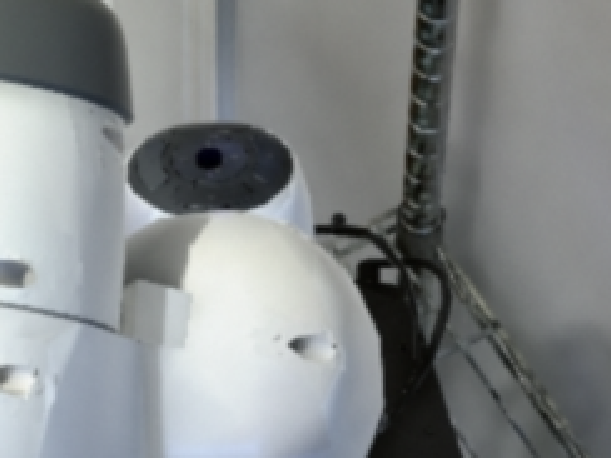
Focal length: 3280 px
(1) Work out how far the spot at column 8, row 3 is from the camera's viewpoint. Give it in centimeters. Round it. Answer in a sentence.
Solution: Its depth is about 93 centimeters.
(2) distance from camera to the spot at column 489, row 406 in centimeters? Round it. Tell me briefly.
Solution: About 203 centimeters.
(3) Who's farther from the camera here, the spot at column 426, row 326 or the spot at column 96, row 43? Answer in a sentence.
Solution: The spot at column 426, row 326, it's more distant.
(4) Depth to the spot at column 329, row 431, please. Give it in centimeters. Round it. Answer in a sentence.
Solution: It's about 99 centimeters away.
